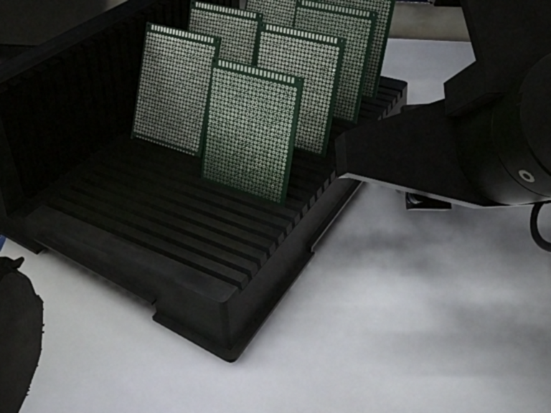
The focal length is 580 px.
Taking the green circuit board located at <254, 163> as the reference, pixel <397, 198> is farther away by 61 mm.
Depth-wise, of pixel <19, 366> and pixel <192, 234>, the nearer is pixel <19, 366>.
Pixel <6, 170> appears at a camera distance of 336 mm.
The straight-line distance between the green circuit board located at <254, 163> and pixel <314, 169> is 44 mm.
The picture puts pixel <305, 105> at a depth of 375 mm.
